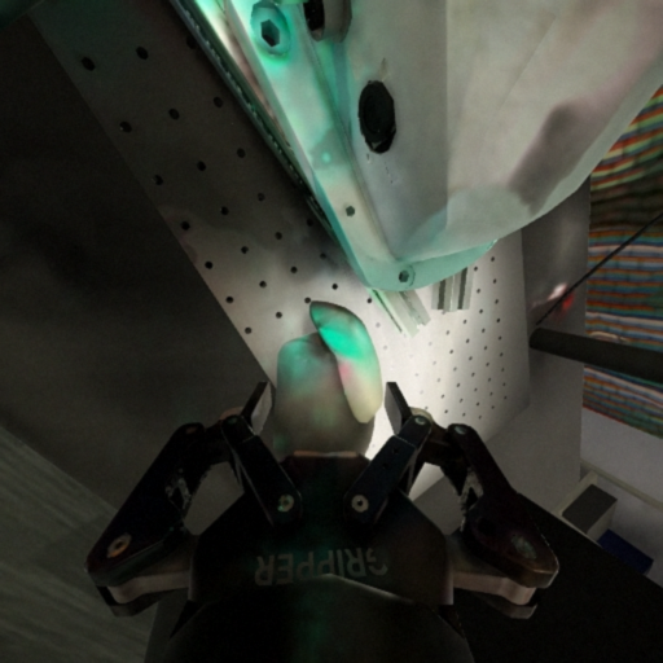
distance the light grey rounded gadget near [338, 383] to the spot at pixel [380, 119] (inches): 4.9
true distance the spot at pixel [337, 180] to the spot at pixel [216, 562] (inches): 6.5
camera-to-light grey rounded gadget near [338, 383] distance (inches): 5.1
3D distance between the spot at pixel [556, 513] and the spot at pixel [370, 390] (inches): 72.9
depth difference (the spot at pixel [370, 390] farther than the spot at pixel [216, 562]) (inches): 2.1
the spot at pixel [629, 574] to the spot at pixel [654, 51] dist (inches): 20.2
